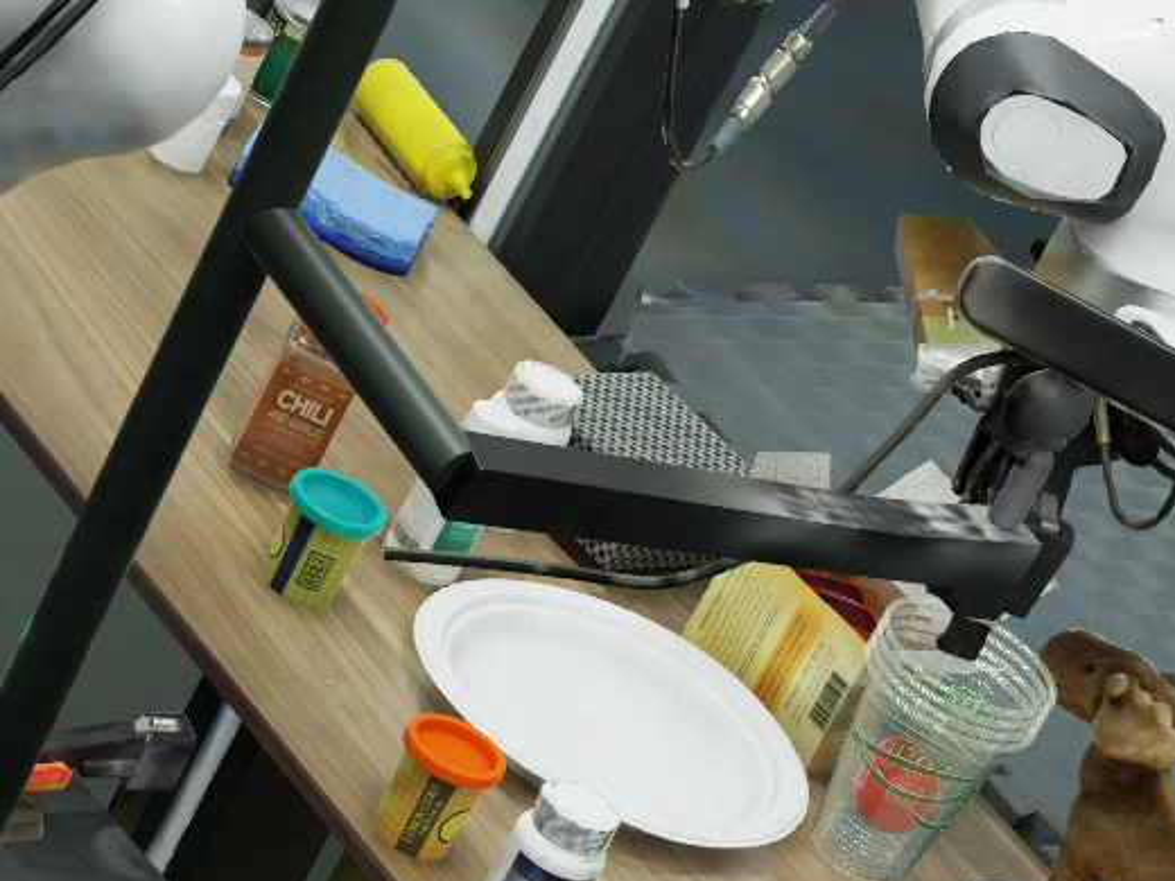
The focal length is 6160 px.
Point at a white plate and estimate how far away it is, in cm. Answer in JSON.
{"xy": [575, 674], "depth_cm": 316.2}
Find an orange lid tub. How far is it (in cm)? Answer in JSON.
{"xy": [412, 812], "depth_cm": 292.2}
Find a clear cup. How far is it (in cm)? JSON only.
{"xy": [909, 794], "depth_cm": 308.6}
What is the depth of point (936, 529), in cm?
248.7
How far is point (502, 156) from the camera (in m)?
3.567
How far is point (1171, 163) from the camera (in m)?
2.874
